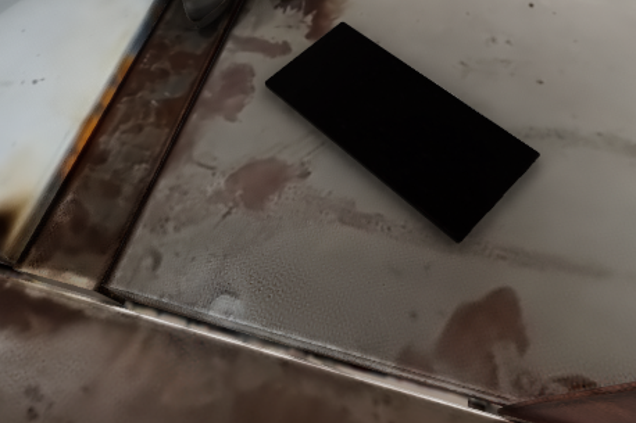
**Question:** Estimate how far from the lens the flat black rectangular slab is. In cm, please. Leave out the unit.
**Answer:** 19.6

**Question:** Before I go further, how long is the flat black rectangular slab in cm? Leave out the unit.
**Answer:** 10.9

